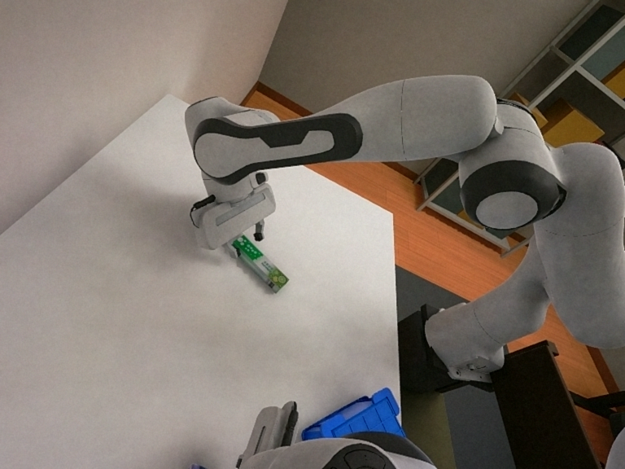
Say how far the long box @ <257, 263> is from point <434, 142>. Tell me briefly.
Close to 419mm.
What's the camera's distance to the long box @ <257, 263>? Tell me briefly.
Roughly 674mm.
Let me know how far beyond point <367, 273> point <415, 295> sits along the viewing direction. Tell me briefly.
by 1251mm
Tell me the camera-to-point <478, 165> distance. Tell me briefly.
417mm or so.
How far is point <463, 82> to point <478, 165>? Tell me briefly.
About 105mm apart.
